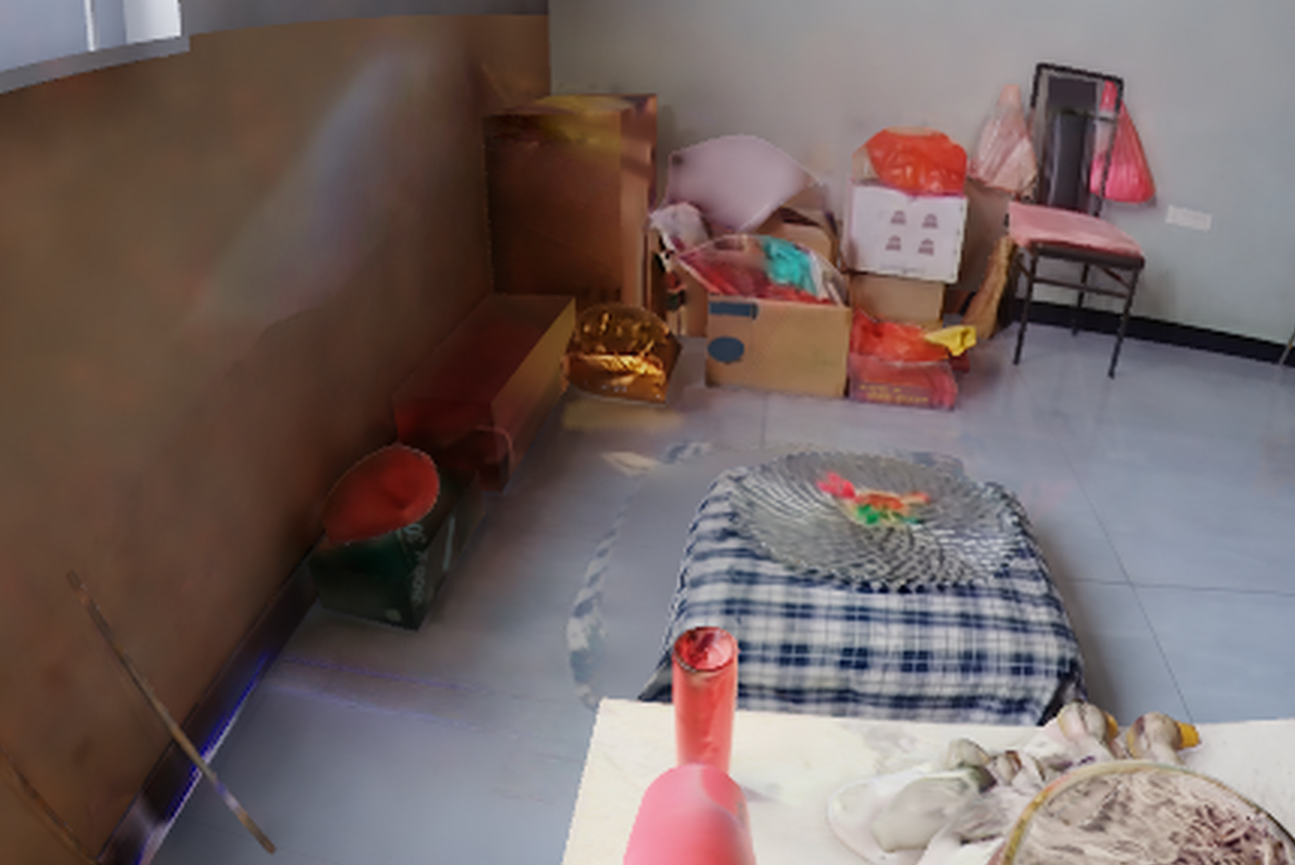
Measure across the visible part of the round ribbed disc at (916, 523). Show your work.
True size ~ 48.0 cm
Opposite edges: (731, 493), (1020, 541)
Apparent size = sqrt((1020 - 731)**2 + (541 - 493)**2) = 293 px
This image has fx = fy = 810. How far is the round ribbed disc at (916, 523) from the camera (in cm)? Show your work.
Depth = focal length * true size / apparent size = 810 * 48.0 / 293 = 132.7 cm
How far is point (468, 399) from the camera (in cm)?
164.0
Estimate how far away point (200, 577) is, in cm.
107.6
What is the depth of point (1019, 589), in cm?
112.7
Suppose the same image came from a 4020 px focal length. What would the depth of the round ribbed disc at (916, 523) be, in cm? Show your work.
Depth = focal length * true size / apparent size = 4020 * 48.0 / 293 = 658.6 cm
